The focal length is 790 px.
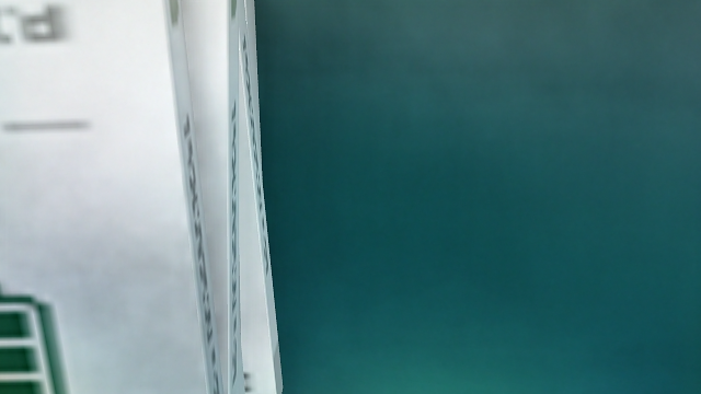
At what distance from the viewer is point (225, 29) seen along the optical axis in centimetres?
14.0

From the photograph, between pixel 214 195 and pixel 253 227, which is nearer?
pixel 214 195

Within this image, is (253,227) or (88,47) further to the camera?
(253,227)

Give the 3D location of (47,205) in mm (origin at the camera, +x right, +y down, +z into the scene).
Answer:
(-53, 1, 137)

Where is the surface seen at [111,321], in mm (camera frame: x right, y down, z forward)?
(-44, 23, 144)

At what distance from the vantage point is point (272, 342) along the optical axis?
21.0 centimetres

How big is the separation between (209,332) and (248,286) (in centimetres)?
5.0

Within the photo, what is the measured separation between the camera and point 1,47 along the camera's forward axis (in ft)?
0.422

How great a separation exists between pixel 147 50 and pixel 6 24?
2.3cm

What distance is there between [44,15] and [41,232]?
1.49 inches

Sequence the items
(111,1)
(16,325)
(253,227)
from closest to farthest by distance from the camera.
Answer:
(111,1) < (16,325) < (253,227)

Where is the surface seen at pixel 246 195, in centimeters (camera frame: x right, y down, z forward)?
(-2.5, 0.0, 19.4)

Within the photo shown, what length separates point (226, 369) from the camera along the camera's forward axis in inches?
6.41

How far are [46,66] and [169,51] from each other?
0.067ft

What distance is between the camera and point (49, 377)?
14.9cm

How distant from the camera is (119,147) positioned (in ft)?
0.438

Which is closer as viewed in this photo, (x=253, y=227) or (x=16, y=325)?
(x=16, y=325)

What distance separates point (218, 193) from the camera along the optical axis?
0.492 ft

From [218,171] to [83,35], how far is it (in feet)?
0.115

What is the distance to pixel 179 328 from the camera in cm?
14.4

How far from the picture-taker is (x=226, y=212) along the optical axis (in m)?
0.151

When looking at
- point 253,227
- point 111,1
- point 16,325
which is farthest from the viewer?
point 253,227
